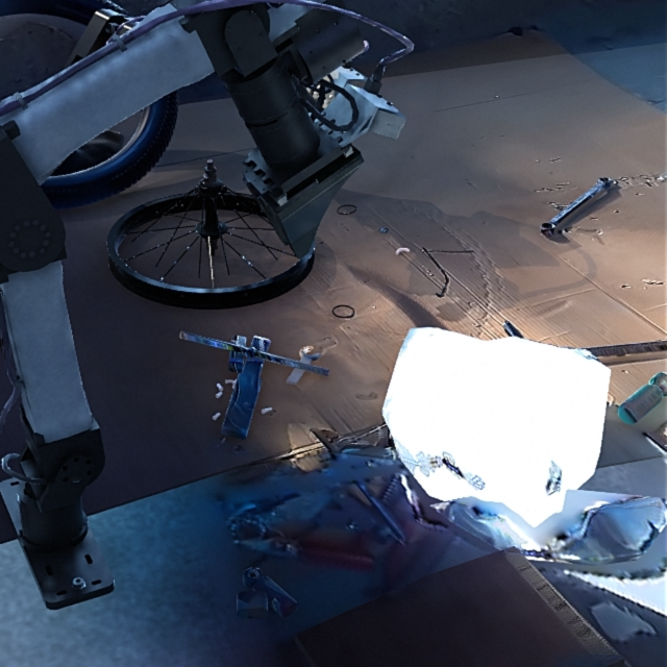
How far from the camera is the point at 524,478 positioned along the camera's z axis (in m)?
1.315

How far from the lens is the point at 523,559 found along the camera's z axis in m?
1.282

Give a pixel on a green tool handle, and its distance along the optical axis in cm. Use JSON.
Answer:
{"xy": [649, 397], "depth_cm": 149.6}

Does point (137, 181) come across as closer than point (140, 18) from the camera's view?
No

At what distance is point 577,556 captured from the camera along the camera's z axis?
4.235 feet

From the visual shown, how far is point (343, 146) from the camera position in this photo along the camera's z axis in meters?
1.173

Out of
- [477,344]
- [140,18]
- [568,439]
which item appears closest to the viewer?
[568,439]

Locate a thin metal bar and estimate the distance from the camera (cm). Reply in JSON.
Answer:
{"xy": [253, 352], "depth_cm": 155.4}

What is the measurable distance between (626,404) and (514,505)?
0.244m

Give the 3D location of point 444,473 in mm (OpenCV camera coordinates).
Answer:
(120, 152, 1356)

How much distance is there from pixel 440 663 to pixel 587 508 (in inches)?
10.45

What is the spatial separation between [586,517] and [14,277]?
638 mm

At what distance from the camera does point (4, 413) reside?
4.091 ft

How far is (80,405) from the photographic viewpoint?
119.4cm

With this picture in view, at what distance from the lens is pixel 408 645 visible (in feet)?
3.867

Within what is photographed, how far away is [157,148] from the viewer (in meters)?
1.939

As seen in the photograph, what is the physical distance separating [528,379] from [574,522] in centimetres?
18.0

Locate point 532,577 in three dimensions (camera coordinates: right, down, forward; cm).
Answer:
(20.0, 24.6, 126.0)

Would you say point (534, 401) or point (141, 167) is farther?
point (141, 167)
